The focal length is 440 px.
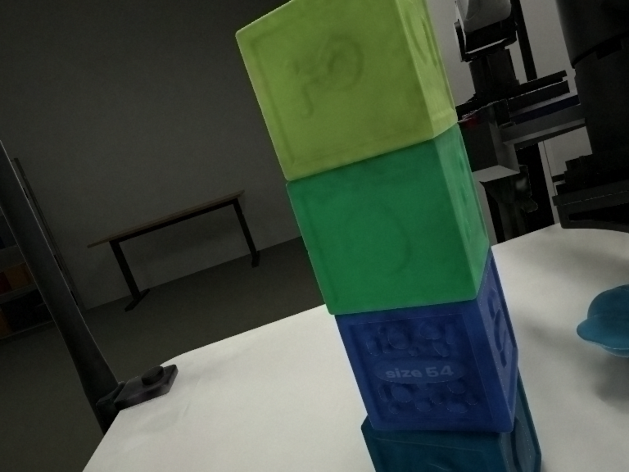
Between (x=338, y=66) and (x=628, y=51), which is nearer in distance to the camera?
(x=338, y=66)

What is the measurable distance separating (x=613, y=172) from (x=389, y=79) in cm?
17.3

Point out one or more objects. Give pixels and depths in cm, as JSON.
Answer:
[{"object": "light green block", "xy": [377, 56], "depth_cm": 13.1}, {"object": "blue block", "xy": [405, 389], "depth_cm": 16.6}]

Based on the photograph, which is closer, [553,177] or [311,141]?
[311,141]

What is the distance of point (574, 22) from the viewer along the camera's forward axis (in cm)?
24.2

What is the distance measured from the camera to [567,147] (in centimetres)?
158.1

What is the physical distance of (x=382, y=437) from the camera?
178 millimetres

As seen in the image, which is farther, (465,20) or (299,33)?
(465,20)

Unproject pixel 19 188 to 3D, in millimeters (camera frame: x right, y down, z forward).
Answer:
(-263, -42, 393)

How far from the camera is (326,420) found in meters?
0.287

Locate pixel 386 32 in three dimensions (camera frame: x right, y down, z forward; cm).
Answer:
(2.1, -5.9, 12.7)

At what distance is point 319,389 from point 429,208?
0.227 metres

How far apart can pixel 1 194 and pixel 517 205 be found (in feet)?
1.774

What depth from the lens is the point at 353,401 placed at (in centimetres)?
29.9

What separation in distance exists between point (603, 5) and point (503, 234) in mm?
579

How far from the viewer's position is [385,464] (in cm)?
18.4

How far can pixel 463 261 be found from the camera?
0.455 ft

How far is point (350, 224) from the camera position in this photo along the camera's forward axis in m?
0.152
